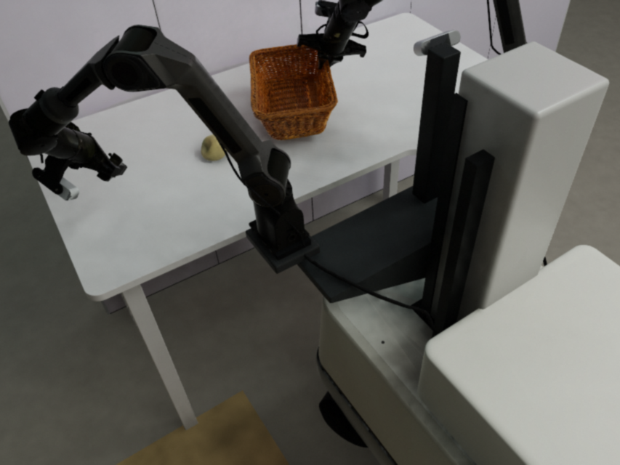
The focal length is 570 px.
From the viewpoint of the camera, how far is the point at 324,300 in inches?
49.69

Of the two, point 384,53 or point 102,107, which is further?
point 384,53

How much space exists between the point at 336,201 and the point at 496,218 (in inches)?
53.83

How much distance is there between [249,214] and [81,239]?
0.342 meters

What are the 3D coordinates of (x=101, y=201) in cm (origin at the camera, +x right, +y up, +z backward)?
(-45.0, 6.7, -125.4)

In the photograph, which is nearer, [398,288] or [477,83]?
[477,83]

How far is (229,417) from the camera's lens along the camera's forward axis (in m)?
1.685

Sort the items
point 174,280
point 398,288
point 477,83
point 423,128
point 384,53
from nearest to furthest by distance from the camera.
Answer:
point 477,83
point 423,128
point 398,288
point 384,53
point 174,280

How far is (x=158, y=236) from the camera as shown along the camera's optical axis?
46.13 inches

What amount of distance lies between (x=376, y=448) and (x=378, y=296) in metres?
0.479

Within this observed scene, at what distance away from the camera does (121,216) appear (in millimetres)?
1217

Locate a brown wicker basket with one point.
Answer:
(306, 106)

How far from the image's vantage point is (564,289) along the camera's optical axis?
1.055 meters

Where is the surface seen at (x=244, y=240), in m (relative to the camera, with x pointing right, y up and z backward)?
(-0.238, -0.028, -2.097)

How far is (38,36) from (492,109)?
3.451 ft

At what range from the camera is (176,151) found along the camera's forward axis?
1365mm

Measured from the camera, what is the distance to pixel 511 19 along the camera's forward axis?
1114 millimetres

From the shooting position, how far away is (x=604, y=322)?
3.284ft
